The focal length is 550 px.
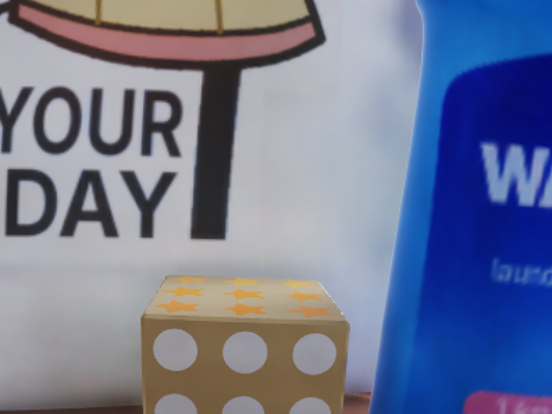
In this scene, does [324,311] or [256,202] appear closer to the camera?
[324,311]

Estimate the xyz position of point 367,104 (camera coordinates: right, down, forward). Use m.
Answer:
(0.037, -0.042, 0.216)

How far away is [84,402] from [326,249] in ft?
0.368

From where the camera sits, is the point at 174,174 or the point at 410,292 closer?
the point at 410,292

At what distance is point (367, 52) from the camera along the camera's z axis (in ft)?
0.707

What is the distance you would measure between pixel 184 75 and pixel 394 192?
0.313 ft

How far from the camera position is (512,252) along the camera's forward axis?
13.3 cm

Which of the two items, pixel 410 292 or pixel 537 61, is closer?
pixel 537 61

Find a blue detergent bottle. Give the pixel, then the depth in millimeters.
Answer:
(526, 382), 131 millimeters

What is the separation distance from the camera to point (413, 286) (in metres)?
0.150

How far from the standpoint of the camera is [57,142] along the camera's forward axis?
0.610 feet

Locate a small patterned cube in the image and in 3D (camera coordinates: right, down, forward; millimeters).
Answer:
(216, 342), at (-16, 35, 139)

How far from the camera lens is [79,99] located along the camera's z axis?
0.616 ft

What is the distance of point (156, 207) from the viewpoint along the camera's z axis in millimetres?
195

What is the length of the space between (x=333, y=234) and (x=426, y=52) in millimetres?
83

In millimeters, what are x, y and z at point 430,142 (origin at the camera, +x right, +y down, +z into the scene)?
(43, -19, 150)

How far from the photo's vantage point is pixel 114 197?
0.627 feet

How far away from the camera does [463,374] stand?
13.7cm

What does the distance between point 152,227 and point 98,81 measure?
0.188ft
